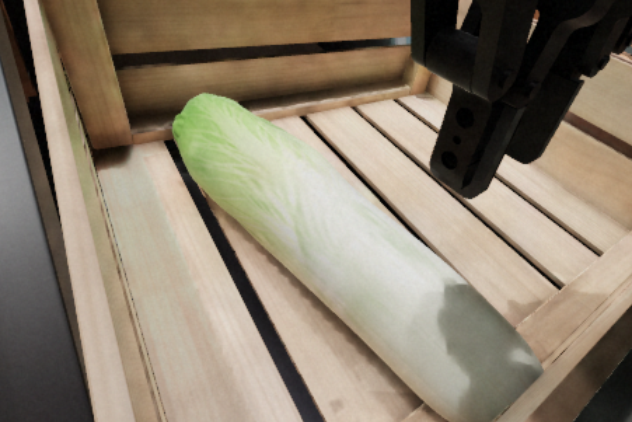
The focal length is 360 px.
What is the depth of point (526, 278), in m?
0.30
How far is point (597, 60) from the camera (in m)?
0.12
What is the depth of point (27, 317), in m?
0.13
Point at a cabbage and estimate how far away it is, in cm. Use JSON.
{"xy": [318, 232], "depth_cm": 20.7}
